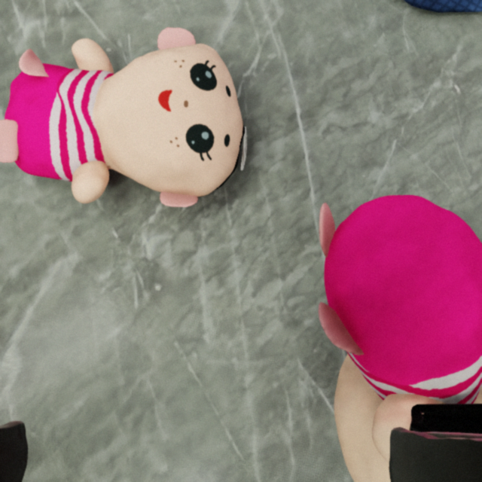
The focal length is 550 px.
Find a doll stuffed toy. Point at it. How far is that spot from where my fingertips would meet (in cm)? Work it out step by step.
Where the fingertips would meet: at (203, 422), depth ≈ 12.4 cm
Doll stuffed toy: at (199, 132), depth ≈ 38.3 cm
Forward = object depth - fingertip depth = 38.3 - 12.4 = 25.9 cm
Right of the fingertips ≈ -2.0 cm
Down from the fingertips ≈ -11.7 cm
Total distance = √(forward² + right² + down²) = √(25.9² + (-2.0)² + (-11.7)²) = 28.5 cm
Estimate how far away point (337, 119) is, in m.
0.492
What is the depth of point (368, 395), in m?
0.257
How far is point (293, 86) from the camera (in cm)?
49.4
